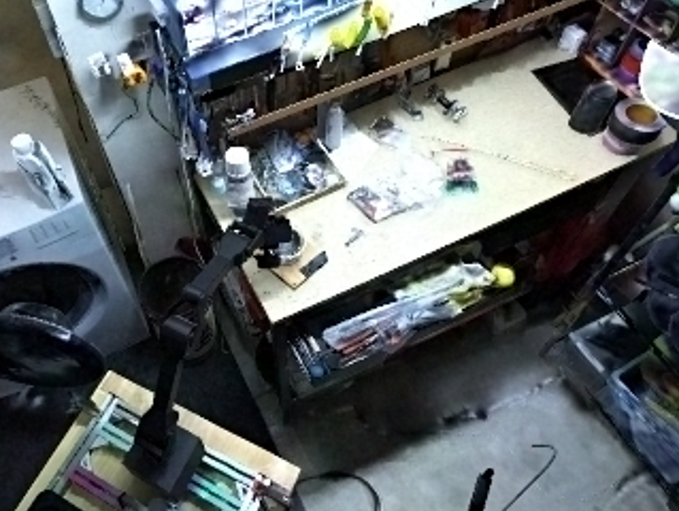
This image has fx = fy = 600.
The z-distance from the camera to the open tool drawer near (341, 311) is 1.91 m.
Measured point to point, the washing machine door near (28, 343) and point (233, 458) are 0.74 m apart.
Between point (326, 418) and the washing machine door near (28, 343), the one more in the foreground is the washing machine door near (28, 343).
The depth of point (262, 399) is 2.46 m.
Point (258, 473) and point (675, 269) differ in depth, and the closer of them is point (258, 473).
